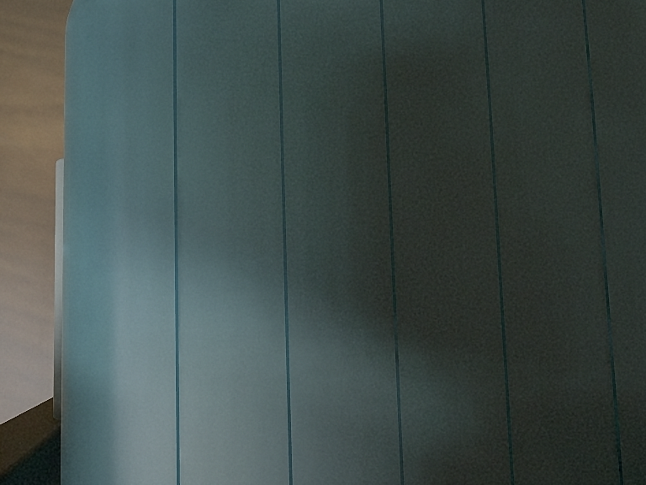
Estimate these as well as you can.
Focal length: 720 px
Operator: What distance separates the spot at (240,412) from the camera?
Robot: Looks like 6.8 centimeters.
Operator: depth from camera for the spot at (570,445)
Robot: 6.9 centimeters or so.
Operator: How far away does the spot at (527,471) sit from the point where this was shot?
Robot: 6.9 centimeters.
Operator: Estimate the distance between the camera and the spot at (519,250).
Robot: Roughly 7.1 centimeters.
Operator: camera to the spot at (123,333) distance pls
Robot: Looks like 6.9 centimeters.
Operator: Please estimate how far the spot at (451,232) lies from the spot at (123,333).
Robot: Around 3.3 centimeters.
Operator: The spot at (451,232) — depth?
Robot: Close to 7.1 centimeters.
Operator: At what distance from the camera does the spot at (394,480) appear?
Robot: The camera is 6.8 centimeters from the spot at (394,480).
